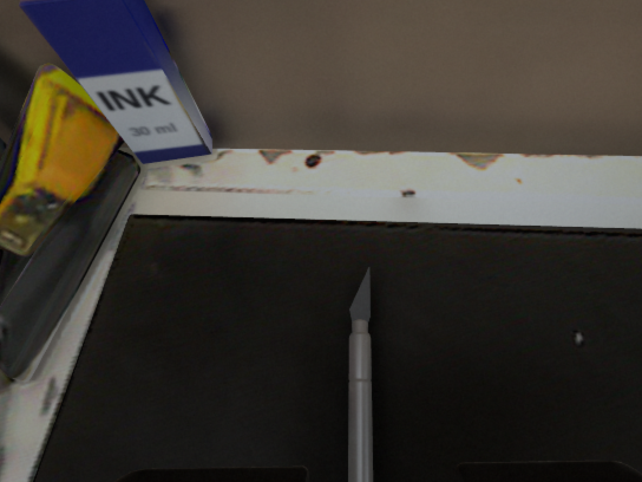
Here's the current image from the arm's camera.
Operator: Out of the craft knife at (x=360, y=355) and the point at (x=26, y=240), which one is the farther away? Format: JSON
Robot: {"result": "point at (x=26, y=240)"}
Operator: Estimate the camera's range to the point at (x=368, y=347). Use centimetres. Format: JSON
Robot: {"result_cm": 16.1}
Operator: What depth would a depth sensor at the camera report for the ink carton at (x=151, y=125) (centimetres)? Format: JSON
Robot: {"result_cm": 23.5}
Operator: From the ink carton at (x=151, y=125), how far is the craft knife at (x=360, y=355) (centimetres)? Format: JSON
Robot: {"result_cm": 16.3}
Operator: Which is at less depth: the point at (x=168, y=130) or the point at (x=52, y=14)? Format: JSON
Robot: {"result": "point at (x=52, y=14)"}
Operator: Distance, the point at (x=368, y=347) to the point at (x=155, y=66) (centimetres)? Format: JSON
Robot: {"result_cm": 15.5}
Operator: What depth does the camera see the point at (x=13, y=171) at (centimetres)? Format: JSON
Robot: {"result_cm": 21.0}
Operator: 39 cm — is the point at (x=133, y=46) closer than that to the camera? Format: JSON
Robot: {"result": true}
